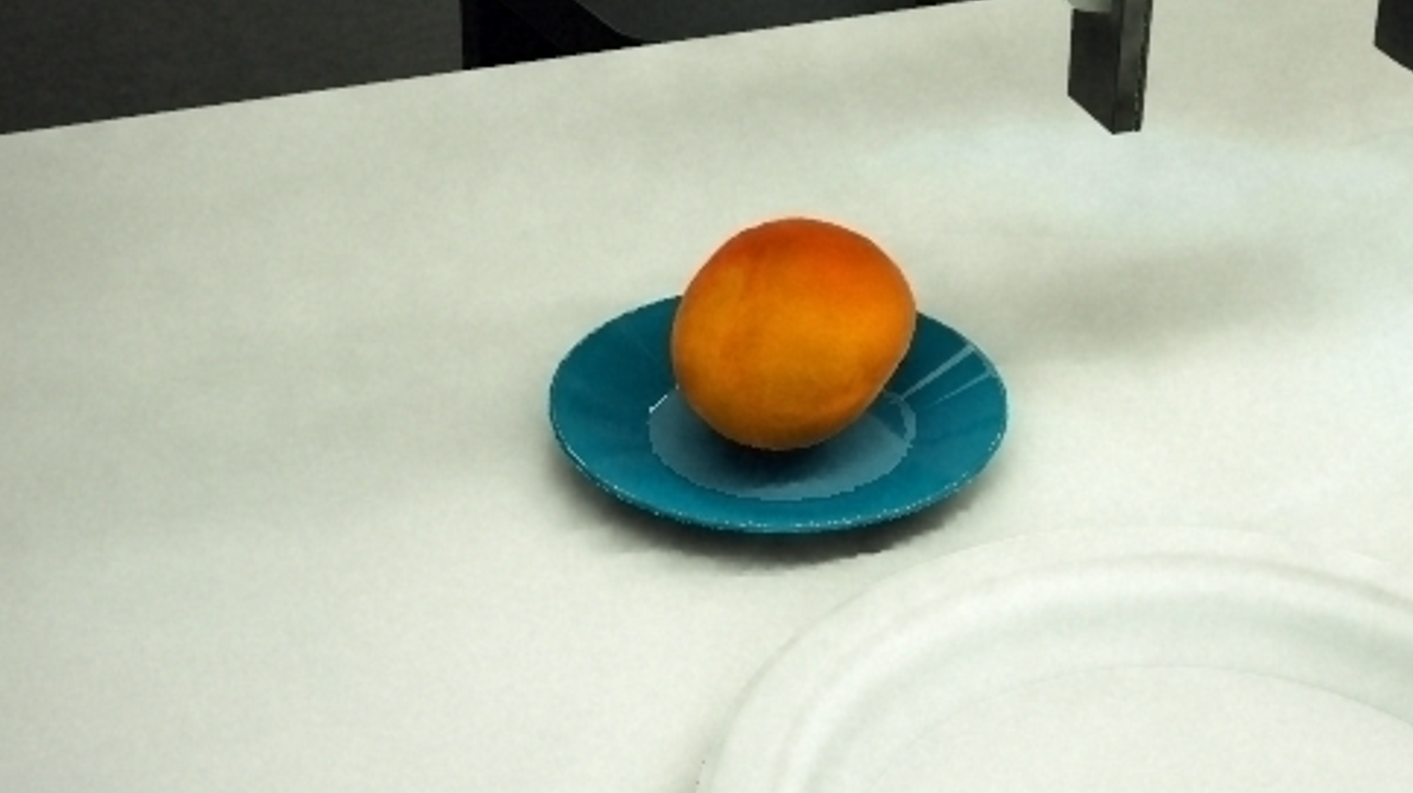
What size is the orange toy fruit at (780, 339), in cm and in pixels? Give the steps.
Physical span ≈ 5.1 cm
Edge pixels: (702, 418), (874, 246)
Span in pixels = √((874 − 702)² + (418 − 246)²) = 243 px
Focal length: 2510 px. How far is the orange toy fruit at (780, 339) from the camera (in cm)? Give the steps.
Distance from the camera = focal length × physical span ÷ span in pixels = 2510 × 5.1 ÷ 243 = 52.7 cm
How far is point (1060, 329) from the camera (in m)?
0.598
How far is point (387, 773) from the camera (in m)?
0.442
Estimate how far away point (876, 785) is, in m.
0.445
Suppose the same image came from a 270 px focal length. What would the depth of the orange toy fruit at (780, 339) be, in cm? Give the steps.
Distance from the camera = focal length × physical span ÷ span in pixels = 270 × 5.1 ÷ 243 = 5.7 cm
